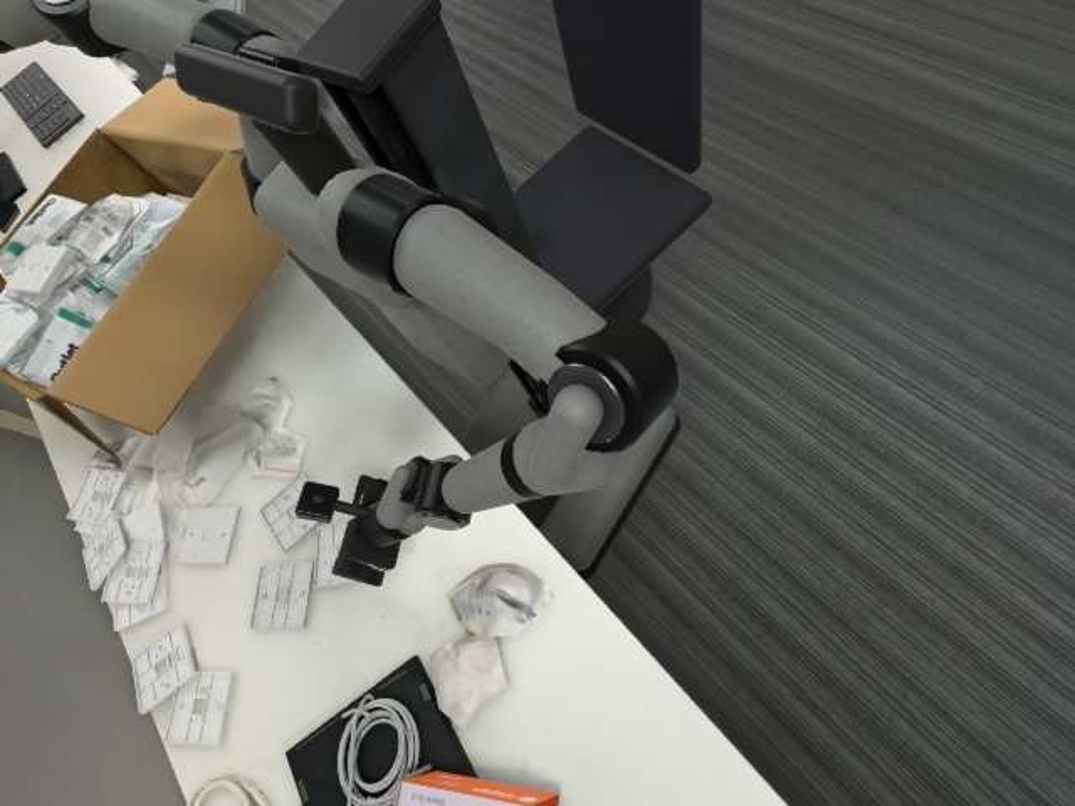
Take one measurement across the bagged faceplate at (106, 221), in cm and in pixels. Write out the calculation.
True size ~ 11.8 cm
Edge pixels: (83, 251), (124, 198)
Size in the image = sqrt((124 - 83)**2 + (251 - 198)**2) = 67 px
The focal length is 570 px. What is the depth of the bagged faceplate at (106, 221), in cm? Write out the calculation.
Distance from the camera = focal length * true size / size in the image = 570 * 11.8 / 67 = 100.4 cm
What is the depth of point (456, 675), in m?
0.701
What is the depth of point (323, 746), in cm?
71.7
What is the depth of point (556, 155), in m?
1.522
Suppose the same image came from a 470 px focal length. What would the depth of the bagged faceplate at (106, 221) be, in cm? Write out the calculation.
Distance from the camera = focal length * true size / size in the image = 470 * 11.8 / 67 = 82.8 cm
